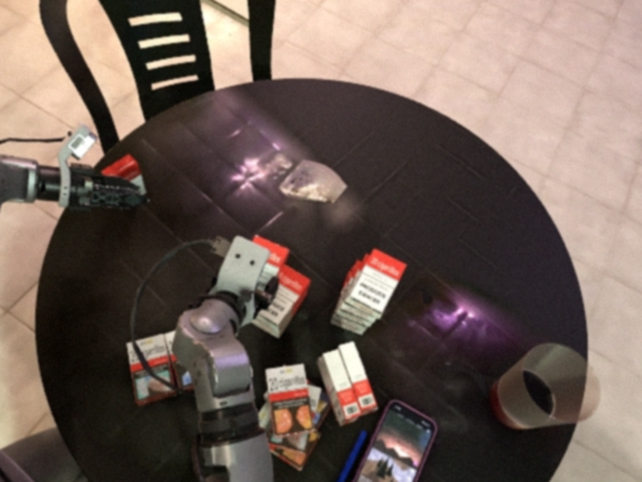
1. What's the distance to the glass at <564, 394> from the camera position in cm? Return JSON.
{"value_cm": 72.6}
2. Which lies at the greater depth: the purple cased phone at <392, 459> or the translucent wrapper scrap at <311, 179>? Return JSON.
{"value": "translucent wrapper scrap"}
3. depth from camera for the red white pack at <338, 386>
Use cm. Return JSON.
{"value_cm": 66.3}
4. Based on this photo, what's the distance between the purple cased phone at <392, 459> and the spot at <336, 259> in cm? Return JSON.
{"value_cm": 33.2}
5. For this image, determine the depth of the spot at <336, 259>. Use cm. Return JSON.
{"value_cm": 87.1}
